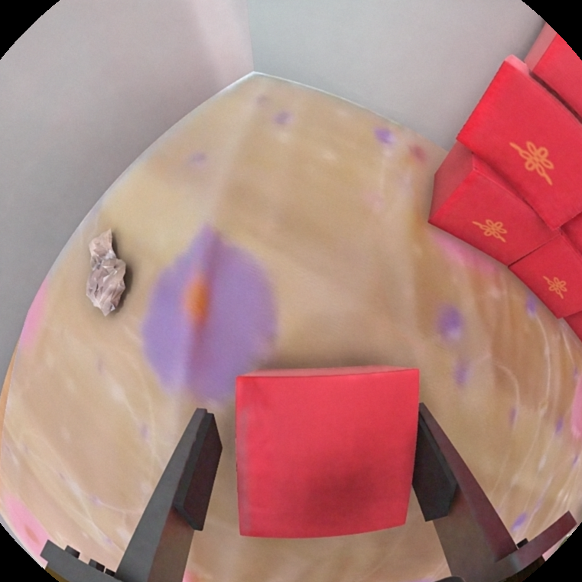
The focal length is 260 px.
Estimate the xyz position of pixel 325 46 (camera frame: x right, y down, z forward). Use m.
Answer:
(0.029, -0.205, 0.144)

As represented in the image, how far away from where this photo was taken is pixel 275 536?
0.212 ft

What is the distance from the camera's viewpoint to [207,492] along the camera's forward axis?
6.7 centimetres

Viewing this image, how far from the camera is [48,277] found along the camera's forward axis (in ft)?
0.456

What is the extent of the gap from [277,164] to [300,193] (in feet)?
0.099

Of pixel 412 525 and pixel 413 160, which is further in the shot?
pixel 413 160

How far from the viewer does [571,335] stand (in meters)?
0.127

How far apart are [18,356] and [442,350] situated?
0.315 meters

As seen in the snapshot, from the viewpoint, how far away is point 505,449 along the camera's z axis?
10.7 cm

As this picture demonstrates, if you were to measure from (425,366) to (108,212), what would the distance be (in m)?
0.236

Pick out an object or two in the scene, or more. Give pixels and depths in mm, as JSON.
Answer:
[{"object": "red box", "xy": [326, 423], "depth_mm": 77}, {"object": "crumpled wrapper", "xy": [100, 286], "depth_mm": 122}]

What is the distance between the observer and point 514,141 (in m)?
0.074

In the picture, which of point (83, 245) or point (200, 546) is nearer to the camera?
point (200, 546)

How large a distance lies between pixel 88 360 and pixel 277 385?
0.438 ft

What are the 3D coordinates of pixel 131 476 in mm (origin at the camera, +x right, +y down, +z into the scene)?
(-97, 113, 105)

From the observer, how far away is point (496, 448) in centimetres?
10.8

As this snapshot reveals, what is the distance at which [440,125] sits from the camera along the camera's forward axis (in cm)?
15.4
